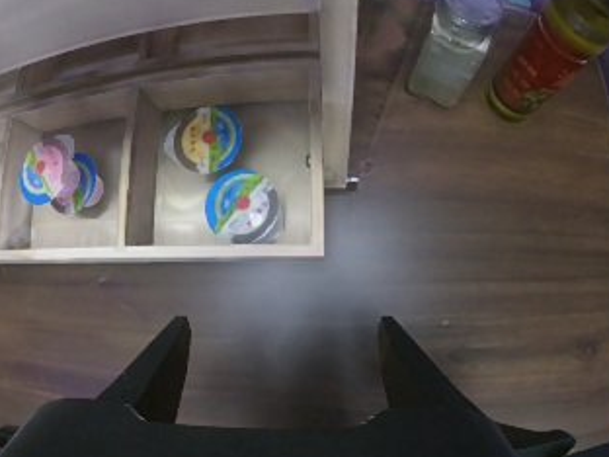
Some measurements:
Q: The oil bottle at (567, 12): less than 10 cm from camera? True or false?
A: false
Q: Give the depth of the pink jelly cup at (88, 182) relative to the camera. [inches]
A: The pink jelly cup at (88, 182) sits about 10.2 in away.
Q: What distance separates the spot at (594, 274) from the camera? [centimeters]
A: 26.4 cm.
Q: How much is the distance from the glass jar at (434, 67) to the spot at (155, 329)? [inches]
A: The distance is about 11.1 in.
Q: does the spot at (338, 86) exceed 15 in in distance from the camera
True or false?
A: false
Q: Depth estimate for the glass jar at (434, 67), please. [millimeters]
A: 245 mm from the camera.
